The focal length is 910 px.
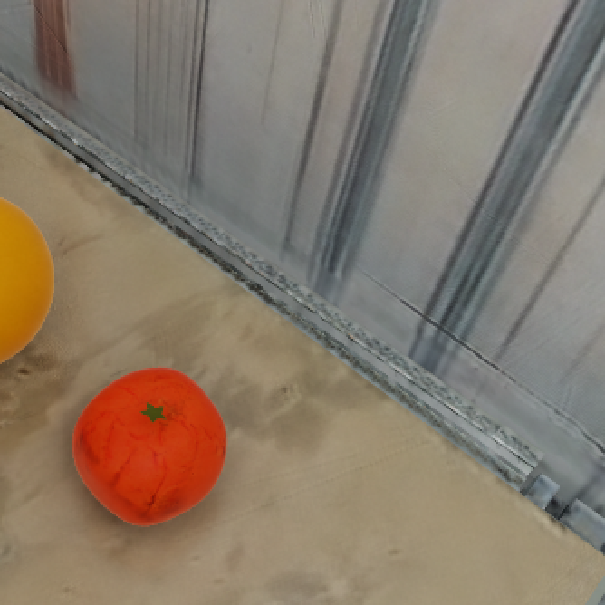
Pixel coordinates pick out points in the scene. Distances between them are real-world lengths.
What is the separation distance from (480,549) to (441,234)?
152 mm

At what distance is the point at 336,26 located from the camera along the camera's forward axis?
0.421 m

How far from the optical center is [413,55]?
1.321ft

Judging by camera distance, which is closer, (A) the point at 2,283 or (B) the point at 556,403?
(A) the point at 2,283

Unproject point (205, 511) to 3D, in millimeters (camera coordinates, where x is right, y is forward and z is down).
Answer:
(-41, 379, 88)

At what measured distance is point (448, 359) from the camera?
499 mm

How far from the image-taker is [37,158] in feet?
1.598

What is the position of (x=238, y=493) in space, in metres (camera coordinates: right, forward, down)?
(-0.028, 0.386, 0.082)

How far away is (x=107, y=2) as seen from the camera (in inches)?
20.17

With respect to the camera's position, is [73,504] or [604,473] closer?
[73,504]

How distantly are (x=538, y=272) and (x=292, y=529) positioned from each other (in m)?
0.163

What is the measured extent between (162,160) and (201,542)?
273 mm

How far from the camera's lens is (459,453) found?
1.367 ft

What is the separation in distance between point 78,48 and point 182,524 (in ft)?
1.033

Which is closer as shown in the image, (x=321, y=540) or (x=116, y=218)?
(x=321, y=540)

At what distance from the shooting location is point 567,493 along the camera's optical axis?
1.634ft

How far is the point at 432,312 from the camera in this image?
1.595ft

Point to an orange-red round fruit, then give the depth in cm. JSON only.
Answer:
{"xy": [174, 433], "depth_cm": 34.2}
